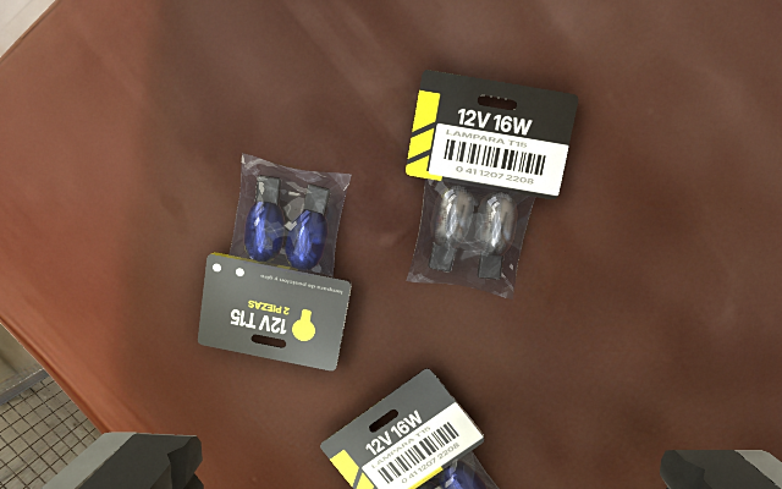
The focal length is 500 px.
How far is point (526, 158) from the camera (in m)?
0.186
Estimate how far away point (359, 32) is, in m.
0.190
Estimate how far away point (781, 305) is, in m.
0.200
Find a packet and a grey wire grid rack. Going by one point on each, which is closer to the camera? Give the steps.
Packet: at (489, 155), depth ≈ 18.6 cm
Grey wire grid rack: at (32, 380), depth ≈ 93.7 cm
Depths: 18.6 < 93.7
Answer: packet
